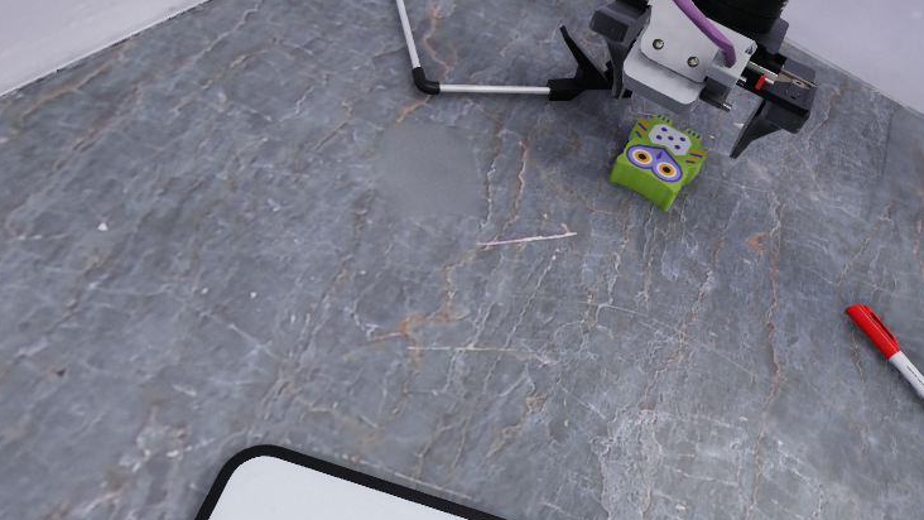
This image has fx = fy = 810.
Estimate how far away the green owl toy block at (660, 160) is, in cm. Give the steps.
Real size ≈ 5.8 cm
Edges: (626, 142), (692, 178)
Size in pixels = √((692 − 626)² + (178 − 142)²) = 75 px
Distance from the camera = focal length × real size / size in pixels = 810 × 5.8 / 75 = 62.6 cm
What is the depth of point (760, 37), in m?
0.470
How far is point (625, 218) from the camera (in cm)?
56.7
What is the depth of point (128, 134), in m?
0.518
